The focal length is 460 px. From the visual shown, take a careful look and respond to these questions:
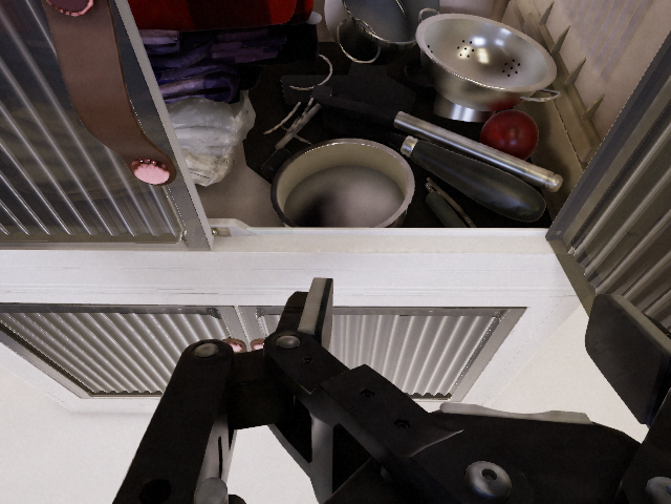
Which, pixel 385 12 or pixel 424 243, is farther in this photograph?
pixel 385 12

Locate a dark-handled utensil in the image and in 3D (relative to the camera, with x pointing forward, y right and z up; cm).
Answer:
[473,183], at (29.4, 8.9, 4.4)

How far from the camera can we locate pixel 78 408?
1.641ft

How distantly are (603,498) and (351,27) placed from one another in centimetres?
32.9

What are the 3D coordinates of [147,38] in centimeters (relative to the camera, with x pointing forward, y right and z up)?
(24.1, -10.0, 11.3)

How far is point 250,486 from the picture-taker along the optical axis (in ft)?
1.532

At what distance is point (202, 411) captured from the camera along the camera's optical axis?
8.8 centimetres

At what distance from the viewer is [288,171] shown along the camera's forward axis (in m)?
0.313

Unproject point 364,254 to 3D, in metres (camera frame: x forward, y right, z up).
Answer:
(0.252, 0.016, -0.001)

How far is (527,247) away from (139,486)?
23.1 centimetres

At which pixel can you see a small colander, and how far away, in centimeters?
(507, 65), 35.4 centimeters

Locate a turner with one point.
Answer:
(364, 80)

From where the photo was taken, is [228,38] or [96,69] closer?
[96,69]

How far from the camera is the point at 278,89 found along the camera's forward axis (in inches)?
15.47

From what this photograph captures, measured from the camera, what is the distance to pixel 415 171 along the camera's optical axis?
1.108 ft

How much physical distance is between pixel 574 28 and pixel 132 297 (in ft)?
1.136

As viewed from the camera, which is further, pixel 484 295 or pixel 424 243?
pixel 484 295

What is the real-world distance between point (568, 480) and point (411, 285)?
7.95 inches

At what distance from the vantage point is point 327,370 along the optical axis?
0.101 metres

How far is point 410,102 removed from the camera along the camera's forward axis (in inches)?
14.42
